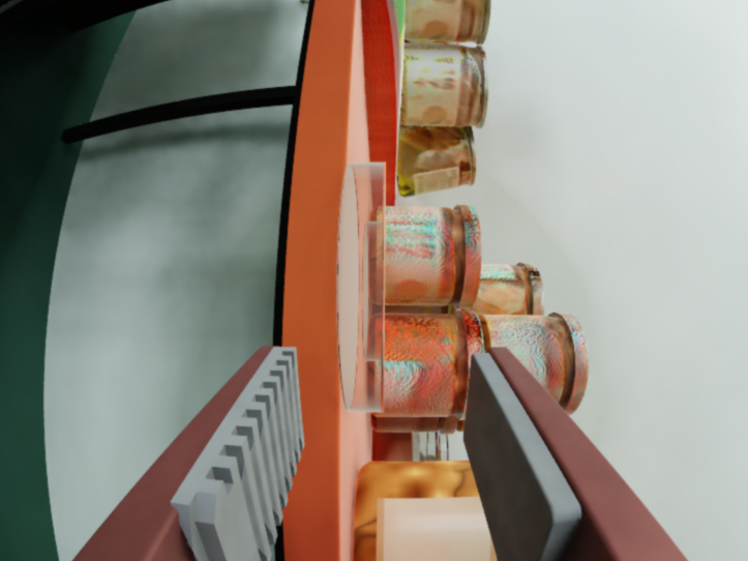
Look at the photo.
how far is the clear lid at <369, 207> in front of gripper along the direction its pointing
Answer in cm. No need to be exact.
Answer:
4 cm
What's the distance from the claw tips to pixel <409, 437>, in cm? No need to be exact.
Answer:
38 cm
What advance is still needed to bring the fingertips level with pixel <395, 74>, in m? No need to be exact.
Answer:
0.18 m
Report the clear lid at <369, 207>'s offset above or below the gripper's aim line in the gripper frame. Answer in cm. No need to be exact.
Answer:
3 cm up
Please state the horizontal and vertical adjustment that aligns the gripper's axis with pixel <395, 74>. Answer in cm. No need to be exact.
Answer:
1 cm right, 11 cm up
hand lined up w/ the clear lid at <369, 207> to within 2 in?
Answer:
yes
